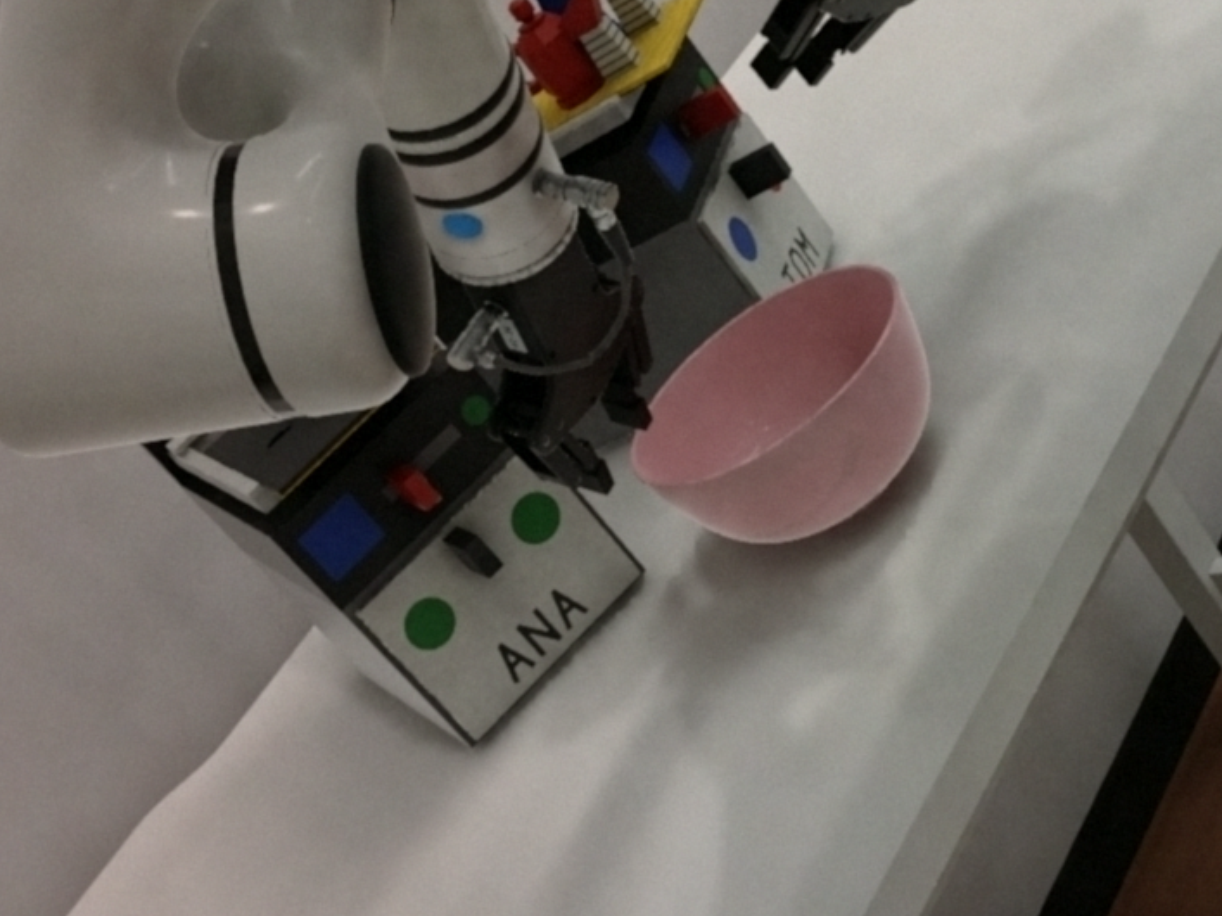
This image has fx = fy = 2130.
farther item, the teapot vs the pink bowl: The teapot.
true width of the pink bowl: 0.13 meters.
